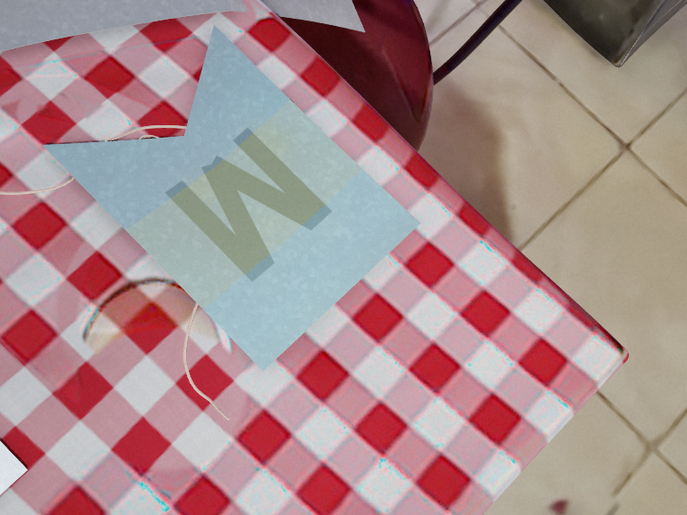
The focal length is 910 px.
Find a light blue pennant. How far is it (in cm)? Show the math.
Location: (240, 190)
Edge pixels: (154, 259), (304, 113)
Span in the image = √((304 - 154)² + (259 - 113)²) = 209 px
Physical span ≈ 11.0 cm
Depth = focal length × physical span / span in the image = 910 × 11.0 / 209 = 47.9 cm
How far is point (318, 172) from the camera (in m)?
0.474
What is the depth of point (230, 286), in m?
0.445
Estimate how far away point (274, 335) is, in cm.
44.1
